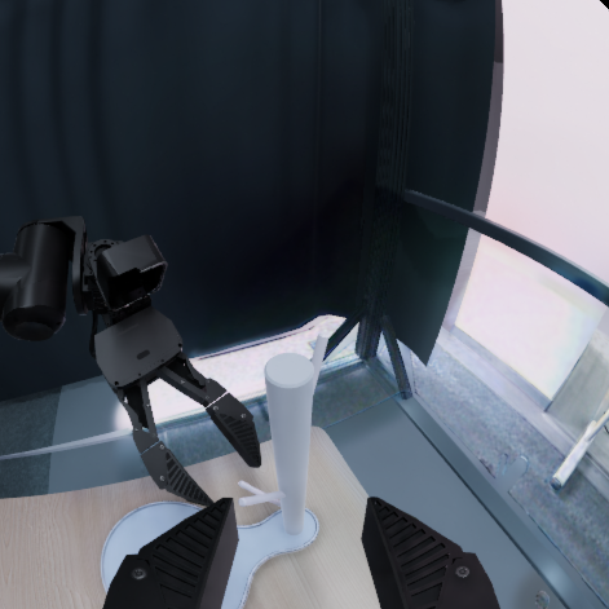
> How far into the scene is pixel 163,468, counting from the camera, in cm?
20.5 centimeters or so.
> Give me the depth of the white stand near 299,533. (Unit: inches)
Its depth is about 9.7 inches.
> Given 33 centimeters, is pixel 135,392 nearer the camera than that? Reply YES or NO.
YES.
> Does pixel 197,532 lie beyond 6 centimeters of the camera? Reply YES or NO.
YES.
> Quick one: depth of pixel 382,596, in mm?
65 millimeters, roughly.
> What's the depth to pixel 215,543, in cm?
7.4 centimeters, roughly.
